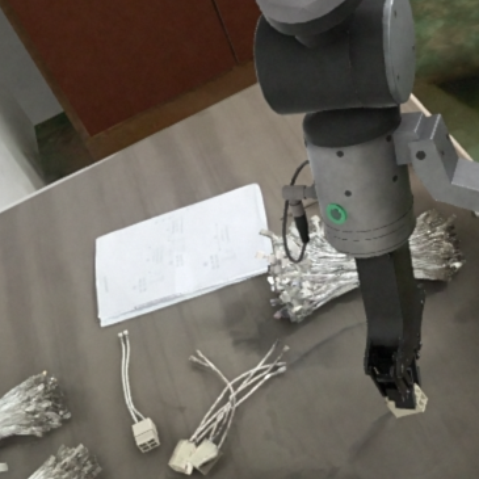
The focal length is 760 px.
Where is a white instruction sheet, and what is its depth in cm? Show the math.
Location: (219, 232)
Endpoints: (95, 284), (267, 225)
Apparent size = √((267 - 95)² + (284 - 225)²) = 182 px
True size ≈ 20.9 cm
Distance = focal length · true size / apparent size = 760 · 20.9 / 182 = 87.3 cm
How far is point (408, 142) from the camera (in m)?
0.423
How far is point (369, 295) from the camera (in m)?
0.494
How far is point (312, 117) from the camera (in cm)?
43.0
